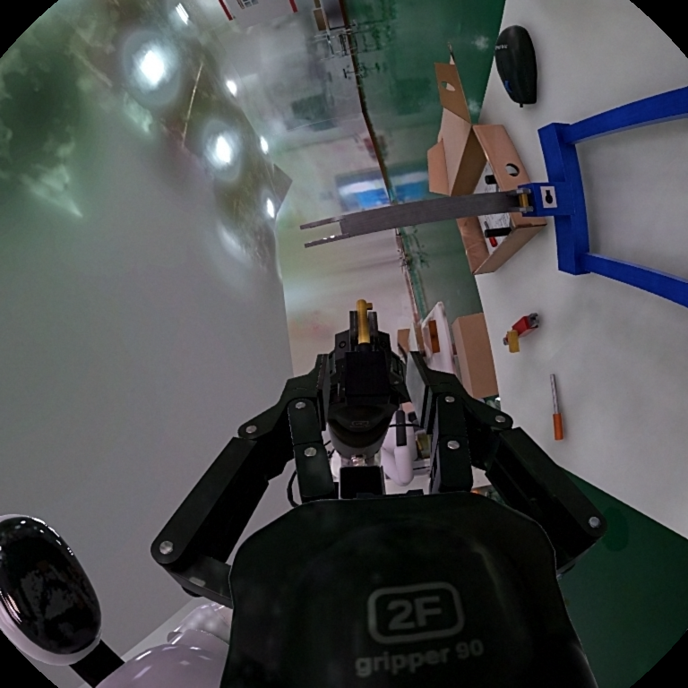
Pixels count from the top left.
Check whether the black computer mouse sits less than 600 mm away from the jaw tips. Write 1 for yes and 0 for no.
1
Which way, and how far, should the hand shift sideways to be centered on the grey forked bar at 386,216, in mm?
Right by 22 mm.
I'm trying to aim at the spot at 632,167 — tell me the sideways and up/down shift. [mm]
Right by 231 mm; up by 156 mm.
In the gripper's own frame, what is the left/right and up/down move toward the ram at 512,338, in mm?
Right by 266 mm; down by 97 mm.
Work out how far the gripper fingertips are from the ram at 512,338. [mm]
398 mm.
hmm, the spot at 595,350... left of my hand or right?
Right.
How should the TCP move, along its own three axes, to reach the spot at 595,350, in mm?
Right by 278 mm; down by 39 mm; forward by 104 mm.
